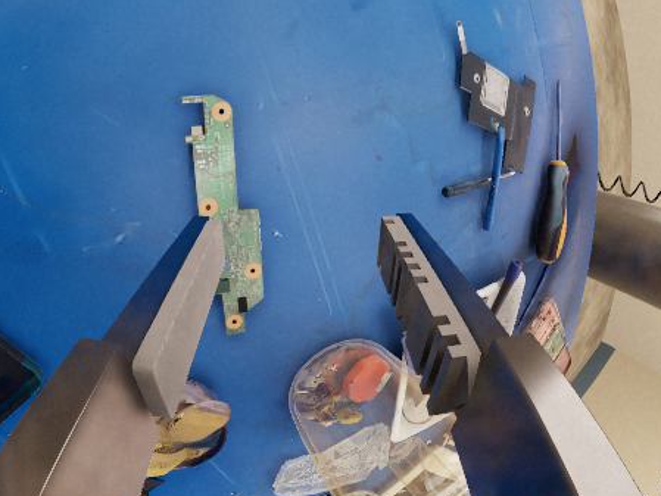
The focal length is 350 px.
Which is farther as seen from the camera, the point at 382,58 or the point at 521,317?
the point at 521,317

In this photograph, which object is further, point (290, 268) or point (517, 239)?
point (517, 239)

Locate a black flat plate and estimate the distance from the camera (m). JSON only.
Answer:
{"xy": [496, 100], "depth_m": 0.208}

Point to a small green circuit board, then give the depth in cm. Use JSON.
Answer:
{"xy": [243, 243], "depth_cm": 16.0}

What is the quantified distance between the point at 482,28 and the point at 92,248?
263 millimetres

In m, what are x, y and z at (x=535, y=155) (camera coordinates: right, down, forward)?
(0.174, -0.071, 0.257)

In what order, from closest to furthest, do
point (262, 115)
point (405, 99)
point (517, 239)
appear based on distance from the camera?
1. point (262, 115)
2. point (405, 99)
3. point (517, 239)

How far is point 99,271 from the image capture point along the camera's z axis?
0.445 feet

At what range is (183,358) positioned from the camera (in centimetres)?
4.7

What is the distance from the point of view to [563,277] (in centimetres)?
36.1

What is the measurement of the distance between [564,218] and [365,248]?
0.196 metres

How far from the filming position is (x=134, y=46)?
111mm

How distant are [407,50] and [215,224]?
0.516 ft

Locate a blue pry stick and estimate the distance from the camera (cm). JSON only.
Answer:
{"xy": [488, 225], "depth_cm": 23.8}

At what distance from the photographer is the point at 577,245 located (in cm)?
35.9

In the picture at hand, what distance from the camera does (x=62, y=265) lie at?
12.6 centimetres

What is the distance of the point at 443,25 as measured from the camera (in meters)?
0.177

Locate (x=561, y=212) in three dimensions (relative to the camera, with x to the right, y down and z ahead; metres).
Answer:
(0.200, -0.024, 0.261)

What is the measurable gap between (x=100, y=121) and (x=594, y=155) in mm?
456

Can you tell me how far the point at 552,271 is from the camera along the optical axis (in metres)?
0.339
